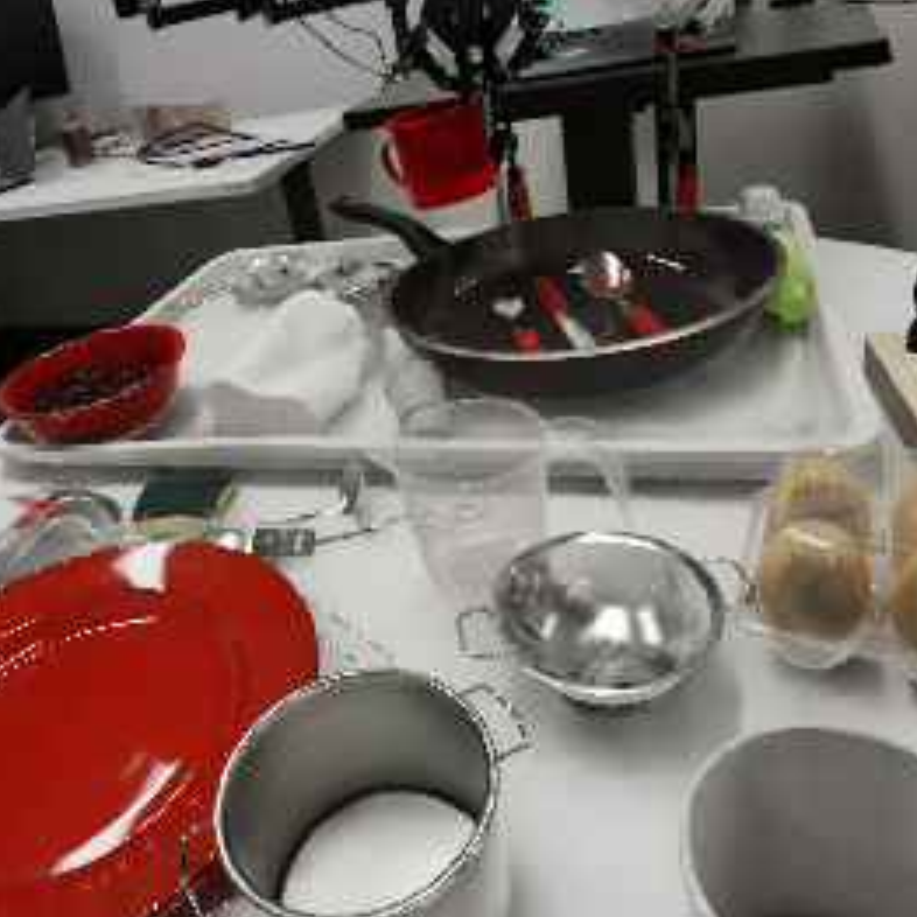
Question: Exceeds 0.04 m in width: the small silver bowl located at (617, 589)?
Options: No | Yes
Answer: Yes

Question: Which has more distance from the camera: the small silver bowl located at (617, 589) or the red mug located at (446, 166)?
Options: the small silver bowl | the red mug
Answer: the red mug

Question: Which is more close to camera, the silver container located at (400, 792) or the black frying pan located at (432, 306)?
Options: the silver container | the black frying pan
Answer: the silver container

